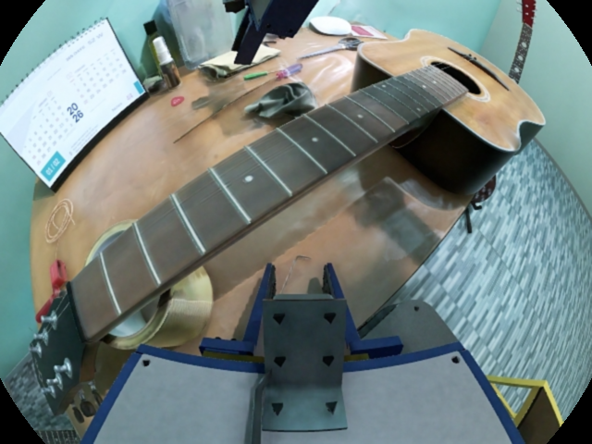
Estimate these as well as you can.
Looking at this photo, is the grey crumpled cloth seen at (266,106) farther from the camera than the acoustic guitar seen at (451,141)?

Yes

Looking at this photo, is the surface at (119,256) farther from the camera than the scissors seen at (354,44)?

No

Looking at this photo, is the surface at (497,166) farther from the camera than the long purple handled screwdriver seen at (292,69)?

No

